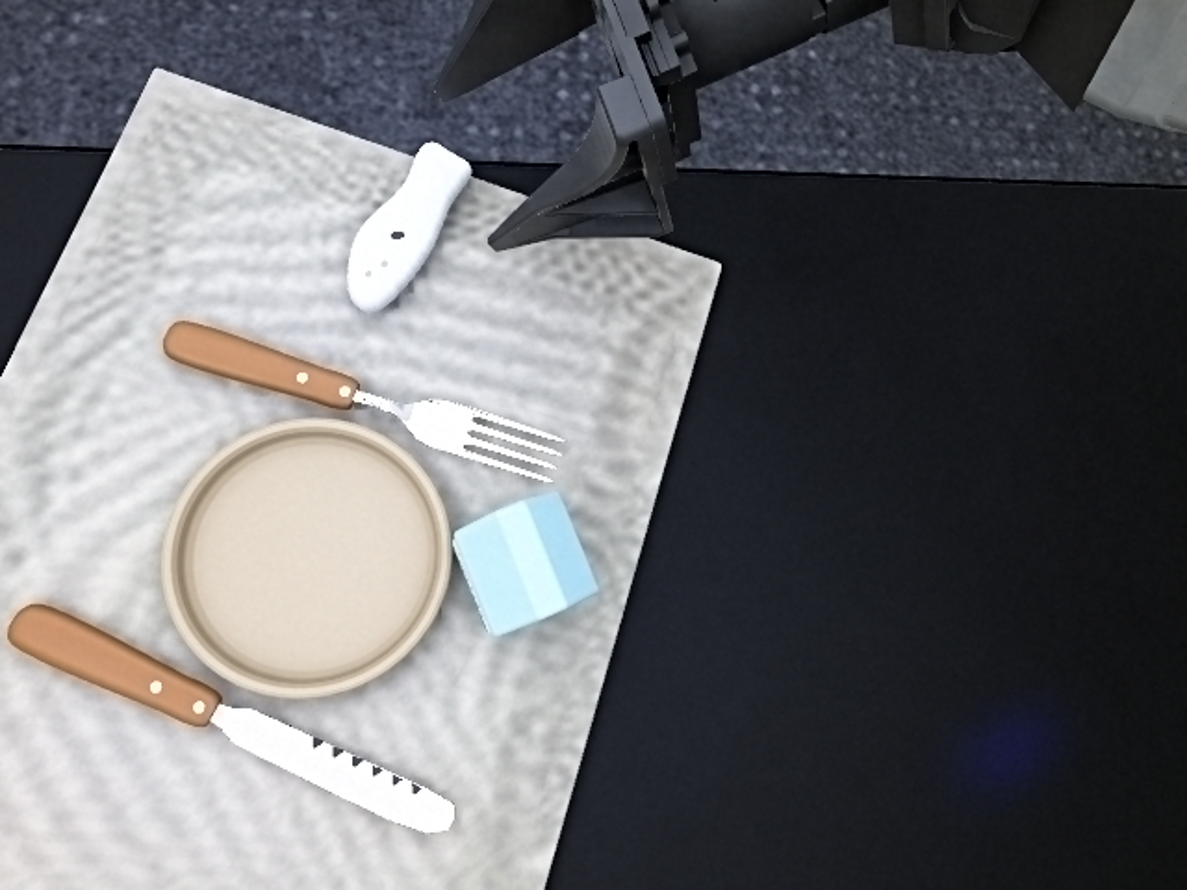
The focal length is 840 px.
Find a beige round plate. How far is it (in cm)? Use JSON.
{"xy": [295, 612], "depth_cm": 37.9}
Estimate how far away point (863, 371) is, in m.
0.459
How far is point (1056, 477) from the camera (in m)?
0.465
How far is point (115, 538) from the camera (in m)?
0.378
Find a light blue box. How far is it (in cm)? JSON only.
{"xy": [540, 559], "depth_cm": 33.2}
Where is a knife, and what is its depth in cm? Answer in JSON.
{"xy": [162, 686], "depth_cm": 36.0}
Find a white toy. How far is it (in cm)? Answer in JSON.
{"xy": [416, 227], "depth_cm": 41.3}
